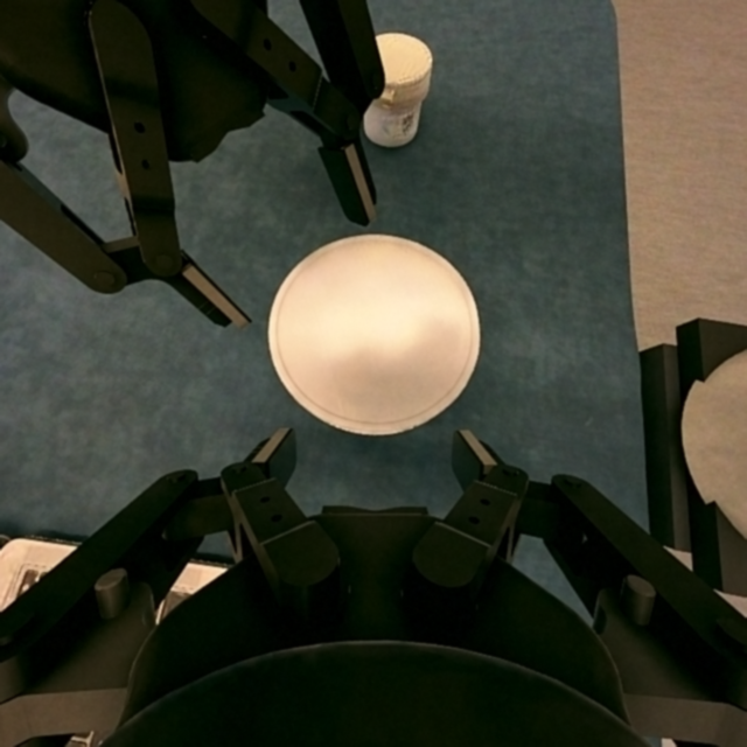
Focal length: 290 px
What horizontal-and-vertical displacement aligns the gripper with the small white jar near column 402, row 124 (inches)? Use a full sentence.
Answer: Aiming the tool tip at the small white jar near column 402, row 124 without moving forward requires 0.9 inches to the right and 8.7 inches up.
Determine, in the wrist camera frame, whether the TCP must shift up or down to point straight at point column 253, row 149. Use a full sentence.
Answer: Going by the hand-eye camera, the hand must shift toward point column 253, row 149 up.
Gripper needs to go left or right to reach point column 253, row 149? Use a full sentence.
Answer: In the photo, point column 253, row 149 is found to the left of the gripper.
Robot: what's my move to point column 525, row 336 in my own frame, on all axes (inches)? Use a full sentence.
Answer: The fingertips will meet point column 525, row 336 after a gripper-frame move of 4.4 inches to the right, 2.0 inches up and 2.9 inches forward.
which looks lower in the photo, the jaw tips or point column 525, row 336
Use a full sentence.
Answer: The jaw tips are lower in the photo.
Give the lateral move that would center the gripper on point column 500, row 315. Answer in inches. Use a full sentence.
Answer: The TCP must translate sideways to align with point column 500, row 315, by 3.7 inches to the right.
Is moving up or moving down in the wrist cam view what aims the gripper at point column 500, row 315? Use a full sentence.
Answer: Judging by the wrist camera, the tool tip reaches alignment with point column 500, row 315 by moving up.
